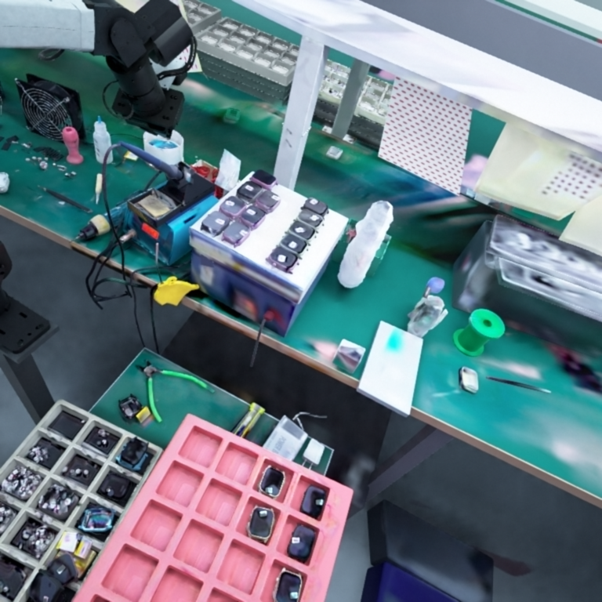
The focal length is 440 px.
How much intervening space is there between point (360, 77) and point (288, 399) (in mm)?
925

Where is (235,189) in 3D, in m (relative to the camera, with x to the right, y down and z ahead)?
(-0.123, -0.211, 0.825)

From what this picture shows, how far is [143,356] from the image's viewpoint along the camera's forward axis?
3.309 ft

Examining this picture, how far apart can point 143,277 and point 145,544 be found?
45.4cm

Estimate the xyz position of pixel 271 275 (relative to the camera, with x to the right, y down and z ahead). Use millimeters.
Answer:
(-49, -42, 724)

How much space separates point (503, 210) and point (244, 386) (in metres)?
0.920

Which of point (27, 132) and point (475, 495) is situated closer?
point (27, 132)

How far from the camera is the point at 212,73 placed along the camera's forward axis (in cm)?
133.9

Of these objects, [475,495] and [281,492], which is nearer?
[281,492]

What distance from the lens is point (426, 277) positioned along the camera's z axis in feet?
3.335

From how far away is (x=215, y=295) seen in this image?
83.4cm

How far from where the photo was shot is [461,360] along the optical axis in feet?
2.916

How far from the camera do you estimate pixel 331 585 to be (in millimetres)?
1248

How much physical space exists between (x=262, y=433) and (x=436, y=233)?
660mm

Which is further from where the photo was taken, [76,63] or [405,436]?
[405,436]

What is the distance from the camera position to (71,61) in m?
1.230

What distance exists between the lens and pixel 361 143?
131.6 centimetres
